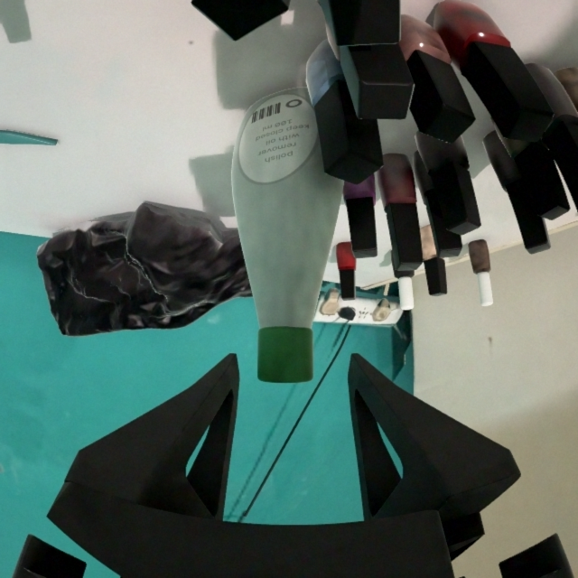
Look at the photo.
Operator: In this picture, how far from the camera is the spot at (129, 260)?
Robot: Seen from the camera, the spot at (129, 260) lies at a depth of 267mm.
Operator: Next, the distance between the black plastic bag at (86, 290) and the spot at (436, 41).
Robot: Measured in 3D, the distance from the black plastic bag at (86, 290) to the spot at (436, 41) is 365mm.
Operator: What's the range from the camera to the spot at (537, 193)?
Robot: The photo places the spot at (537, 193) at a depth of 108mm.
Operator: What distance separates the pale green bottle at (275, 191) from the camera?
Robot: Measured from the camera, the pale green bottle at (275, 191) is 119mm away.
Operator: What depth would a depth sensor at the camera report for the spot at (436, 41)?
Robot: The distance from the camera to the spot at (436, 41) is 77mm.
Operator: The spot at (294, 355) — depth?
Robot: The spot at (294, 355) lies at roughly 106mm from the camera.
Operator: Is the black plastic bag at (86, 290) less than 160mm out from the lens?
Robot: No
